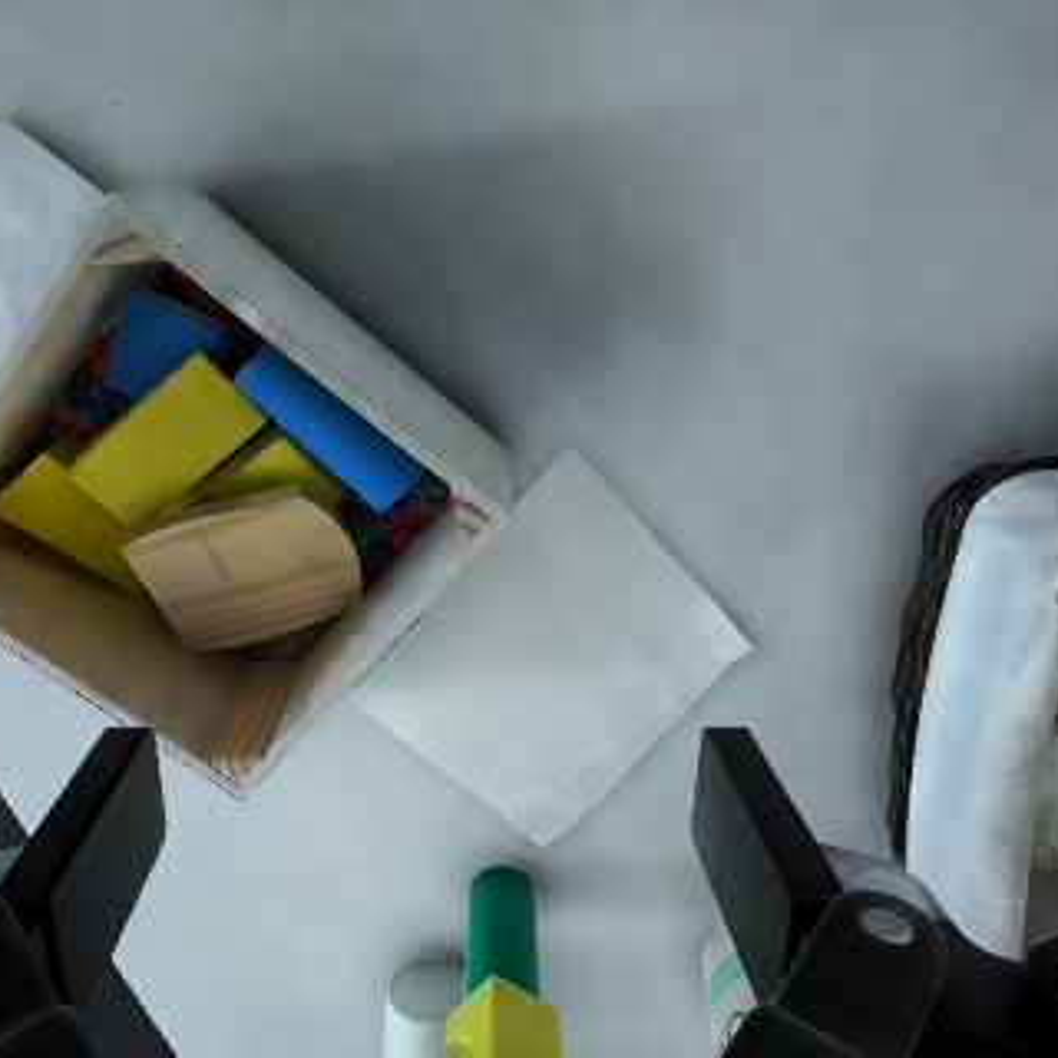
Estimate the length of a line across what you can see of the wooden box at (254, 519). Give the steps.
True span ≈ 13.1 cm
Edge pixels: (6, 356), (412, 623)
Span in pixels = √((412 - 6)² + (623 - 356)²) = 486 px
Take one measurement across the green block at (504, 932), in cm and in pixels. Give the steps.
True span ≈ 2.8 cm
Edge pixels: (466, 934), (538, 931)
Span in pixels = √((538 - 466)² + (934 - 931)²) = 72 px
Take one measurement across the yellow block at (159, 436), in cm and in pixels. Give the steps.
True span ≈ 3.0 cm
Edge pixels: (132, 405), (198, 482)
Span in pixels = √((198 - 132)² + (482 - 405)²) = 101 px
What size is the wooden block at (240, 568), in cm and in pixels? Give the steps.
True span ≈ 7.0 cm
Edge pixels: (152, 594), (353, 537)
Span in pixels = √((353 - 152)² + (594 - 537)²) = 209 px
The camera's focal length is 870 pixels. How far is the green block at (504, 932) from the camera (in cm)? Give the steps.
Distance = focal length · true span / span in pixels = 870 · 2.8 / 72 = 33.8 cm
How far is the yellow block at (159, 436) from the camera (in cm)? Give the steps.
Distance = focal length · true span / span in pixels = 870 · 3.0 / 101 = 25.8 cm
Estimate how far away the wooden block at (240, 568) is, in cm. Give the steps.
Distance = focal length · true span / span in pixels = 870 · 7.0 / 209 = 29.1 cm
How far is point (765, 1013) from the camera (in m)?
0.08
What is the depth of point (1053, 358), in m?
0.28
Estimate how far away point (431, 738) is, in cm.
34.3
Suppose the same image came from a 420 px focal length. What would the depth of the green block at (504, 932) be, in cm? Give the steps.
Distance = focal length · true span / span in pixels = 420 · 2.8 / 72 = 16.3 cm
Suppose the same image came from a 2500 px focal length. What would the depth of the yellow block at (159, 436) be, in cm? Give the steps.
Distance = focal length · true span / span in pixels = 2500 · 3.0 / 101 = 74.3 cm
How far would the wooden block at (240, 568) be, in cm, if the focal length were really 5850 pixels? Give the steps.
Distance = focal length · true span / span in pixels = 5850 · 7.0 / 209 = 195.9 cm
